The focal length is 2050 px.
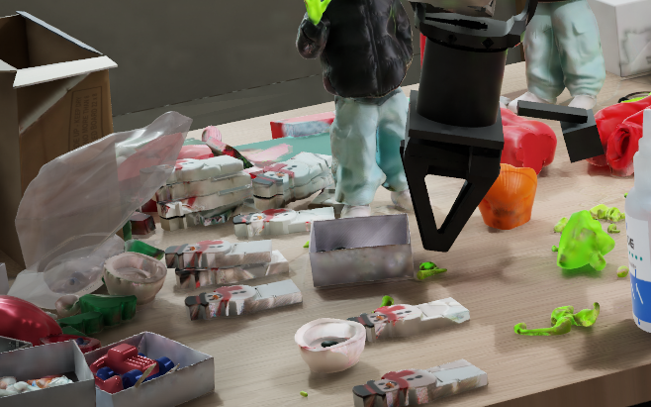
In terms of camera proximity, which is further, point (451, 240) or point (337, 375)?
point (451, 240)

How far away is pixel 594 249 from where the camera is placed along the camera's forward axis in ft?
4.661

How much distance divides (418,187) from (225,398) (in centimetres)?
23.8

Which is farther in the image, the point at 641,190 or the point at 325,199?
the point at 325,199

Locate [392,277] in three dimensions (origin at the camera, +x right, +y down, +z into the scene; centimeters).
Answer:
(4.8, 5.3, 146.2)

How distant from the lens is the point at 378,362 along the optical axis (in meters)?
1.314

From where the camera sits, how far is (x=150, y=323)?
1.438 m

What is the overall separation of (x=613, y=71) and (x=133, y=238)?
1.765 ft

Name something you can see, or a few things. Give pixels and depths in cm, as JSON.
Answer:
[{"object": "white glue bottle", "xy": [645, 244], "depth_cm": 128.0}, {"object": "translucent plastic bag", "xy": [85, 199], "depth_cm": 145.0}]

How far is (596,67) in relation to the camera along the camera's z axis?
1814 millimetres

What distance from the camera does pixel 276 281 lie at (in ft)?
4.884

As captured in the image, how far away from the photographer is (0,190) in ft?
5.308

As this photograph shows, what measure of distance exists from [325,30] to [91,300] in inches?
10.59

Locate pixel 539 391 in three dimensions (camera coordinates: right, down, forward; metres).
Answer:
(0.129, 0.113, 1.238)

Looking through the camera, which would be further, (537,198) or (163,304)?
(537,198)

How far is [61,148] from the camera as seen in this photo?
5.093 ft

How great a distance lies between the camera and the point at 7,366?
1273 mm

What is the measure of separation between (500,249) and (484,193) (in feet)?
0.240
